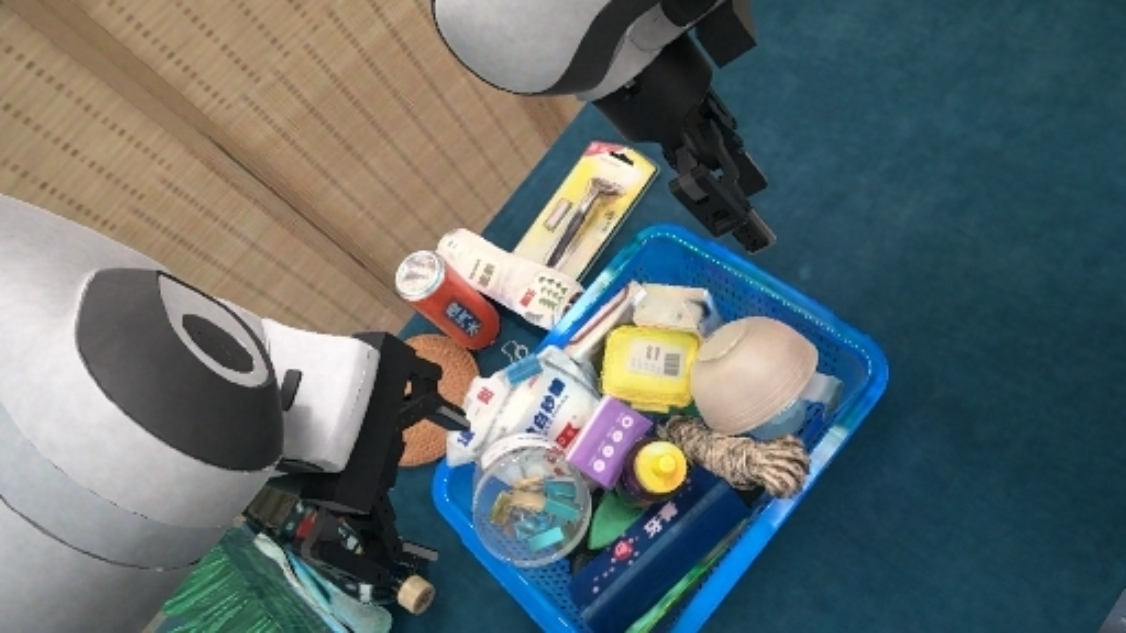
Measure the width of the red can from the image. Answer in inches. 2.2 in
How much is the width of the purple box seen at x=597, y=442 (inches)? 1.6 in
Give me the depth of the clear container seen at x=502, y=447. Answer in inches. 26.5 in
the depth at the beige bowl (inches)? 24.2 in
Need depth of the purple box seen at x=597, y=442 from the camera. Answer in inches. 25.1 in
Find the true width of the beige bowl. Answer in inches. 4.1 in
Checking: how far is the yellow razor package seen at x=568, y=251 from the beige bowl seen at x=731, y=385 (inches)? 11.9 in
